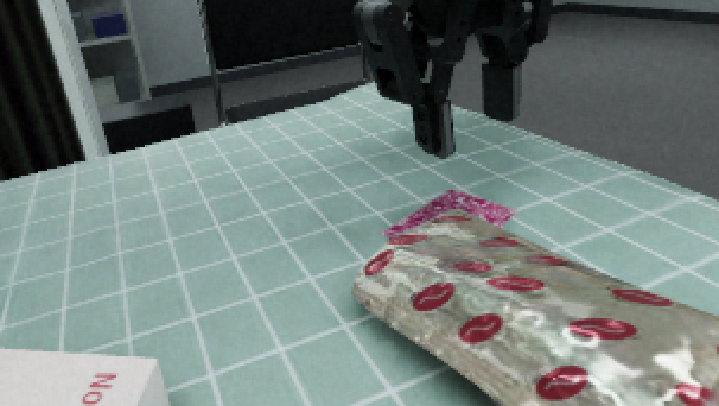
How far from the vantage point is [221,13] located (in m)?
1.31

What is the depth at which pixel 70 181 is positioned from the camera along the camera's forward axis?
45.6 cm

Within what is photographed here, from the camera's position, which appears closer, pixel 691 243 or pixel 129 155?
pixel 691 243

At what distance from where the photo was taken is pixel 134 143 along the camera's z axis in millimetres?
1640

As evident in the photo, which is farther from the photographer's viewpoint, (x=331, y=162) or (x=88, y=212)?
(x=331, y=162)

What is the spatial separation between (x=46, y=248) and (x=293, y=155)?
0.24m

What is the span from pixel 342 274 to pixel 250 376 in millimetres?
94

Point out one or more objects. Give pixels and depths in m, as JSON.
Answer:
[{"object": "shiny foil package", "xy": [672, 371], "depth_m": 0.206}]

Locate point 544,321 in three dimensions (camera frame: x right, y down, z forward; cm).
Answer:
(7.4, 4.9, 22.6)

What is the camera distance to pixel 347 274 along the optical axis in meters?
0.32

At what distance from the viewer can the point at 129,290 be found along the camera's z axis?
0.31m

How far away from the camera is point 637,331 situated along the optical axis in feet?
0.72

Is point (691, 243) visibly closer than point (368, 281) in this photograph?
No

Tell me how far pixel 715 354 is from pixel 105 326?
0.952 ft

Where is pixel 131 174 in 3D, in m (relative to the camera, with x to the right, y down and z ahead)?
(-0.235, -0.029, 0.464)

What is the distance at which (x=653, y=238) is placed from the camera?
34.8 centimetres

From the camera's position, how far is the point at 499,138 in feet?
1.64

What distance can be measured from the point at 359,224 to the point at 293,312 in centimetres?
10.2
